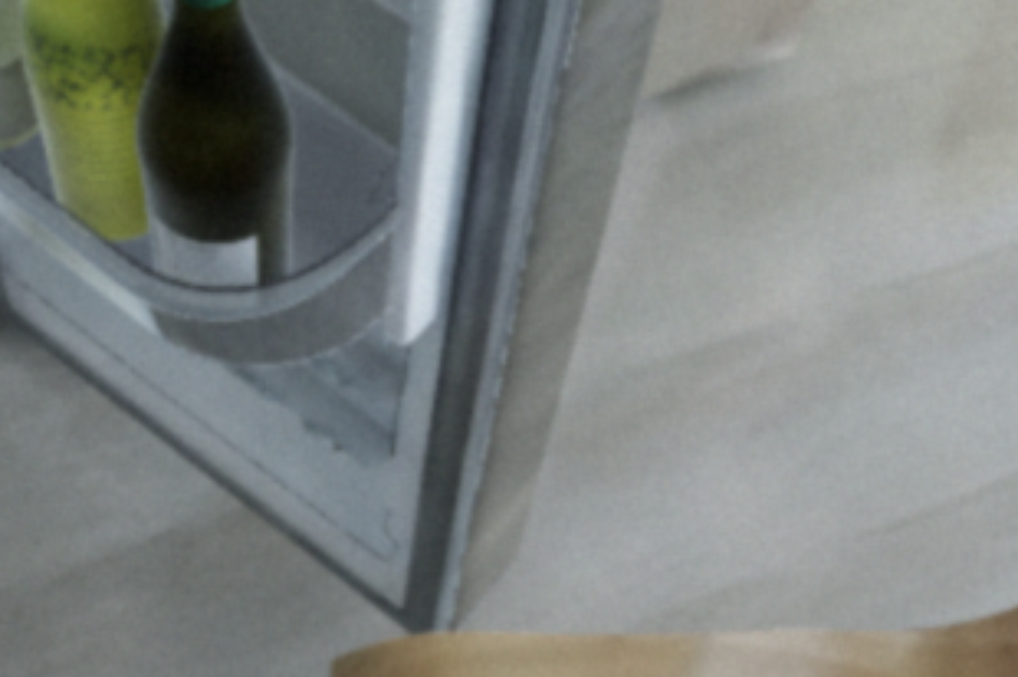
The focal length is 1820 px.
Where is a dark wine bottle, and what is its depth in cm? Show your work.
Location: (228, 215)
Edges: (142, 90), (285, 90)
Size in pixels = 285 - 142 = 143 px
True size ≈ 6.5 cm
Depth = focal length × true size / size in pixels = 1820 × 6.5 / 143 = 82.7 cm
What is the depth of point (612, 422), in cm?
168.7
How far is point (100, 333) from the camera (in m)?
1.418
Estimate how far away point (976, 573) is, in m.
1.650
